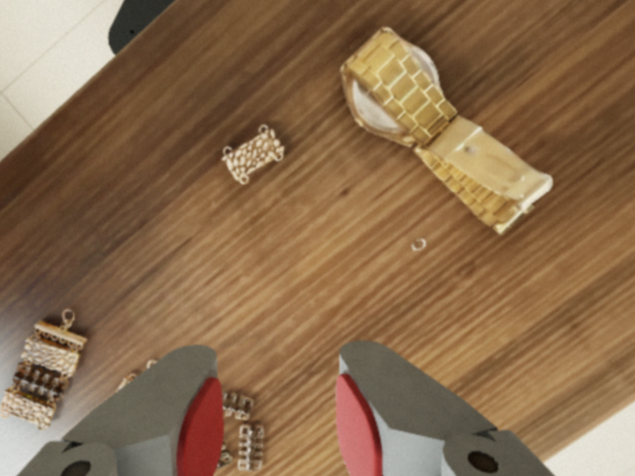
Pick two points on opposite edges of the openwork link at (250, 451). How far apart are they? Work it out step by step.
Actual size ≈ 2.7 cm
Edges: (249, 472), (252, 424)
Apparent size = √((252 − 249)² + (472 − 424)²) = 48 px
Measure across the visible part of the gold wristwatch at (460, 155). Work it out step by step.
Actual size ≈ 11.1 cm
Edges: (355, 52), (522, 217)
Apparent size = √((522 − 355)² + (217 − 52)²) = 235 px
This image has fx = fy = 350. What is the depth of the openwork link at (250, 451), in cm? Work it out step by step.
Distance from the camera = focal length × actual size ÷ apparent size = 350 × 2.7 ÷ 48 = 19.7 cm
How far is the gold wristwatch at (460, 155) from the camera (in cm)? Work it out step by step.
Distance from the camera = focal length × actual size ÷ apparent size = 350 × 11.1 ÷ 235 = 16.5 cm
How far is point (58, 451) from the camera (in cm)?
8.4
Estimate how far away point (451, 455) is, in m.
0.08
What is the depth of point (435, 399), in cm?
10.0
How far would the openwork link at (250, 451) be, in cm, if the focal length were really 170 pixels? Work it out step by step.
Distance from the camera = focal length × actual size ÷ apparent size = 170 × 2.7 ÷ 48 = 9.6 cm
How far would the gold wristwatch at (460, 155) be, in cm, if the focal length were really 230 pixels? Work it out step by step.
Distance from the camera = focal length × actual size ÷ apparent size = 230 × 11.1 ÷ 235 = 10.9 cm
